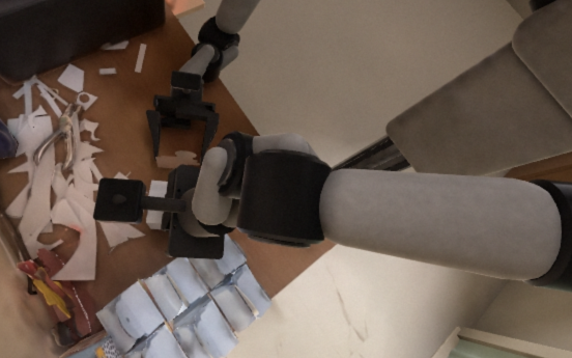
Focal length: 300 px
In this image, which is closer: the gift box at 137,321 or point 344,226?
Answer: point 344,226
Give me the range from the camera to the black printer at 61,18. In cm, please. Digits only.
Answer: 41.8
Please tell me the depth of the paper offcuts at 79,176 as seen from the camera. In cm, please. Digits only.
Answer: 46.6
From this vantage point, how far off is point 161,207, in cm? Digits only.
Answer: 28.9
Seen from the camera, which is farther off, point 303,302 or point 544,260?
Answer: point 303,302
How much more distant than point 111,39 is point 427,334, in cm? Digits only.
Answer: 112.0
